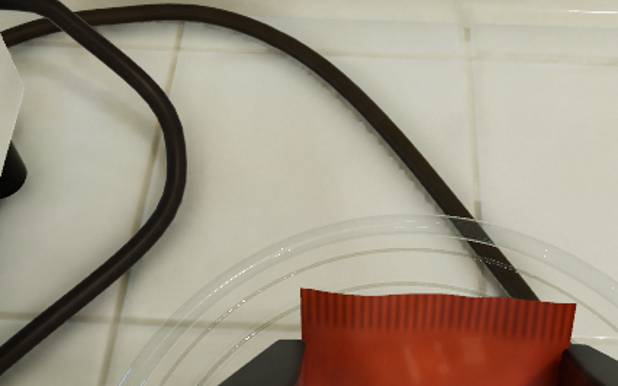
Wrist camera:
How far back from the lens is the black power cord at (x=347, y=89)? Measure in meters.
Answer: 0.270 m from the camera.
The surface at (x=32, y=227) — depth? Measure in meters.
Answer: It's 0.253 m away.
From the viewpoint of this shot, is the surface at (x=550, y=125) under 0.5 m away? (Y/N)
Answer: Y
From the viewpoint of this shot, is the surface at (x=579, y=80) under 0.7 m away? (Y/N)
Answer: Y
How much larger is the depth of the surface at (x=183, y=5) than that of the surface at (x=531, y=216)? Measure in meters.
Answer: The surface at (x=183, y=5) is farther by 0.047 m.
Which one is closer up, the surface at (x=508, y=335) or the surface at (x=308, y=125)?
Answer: The surface at (x=508, y=335), I think.
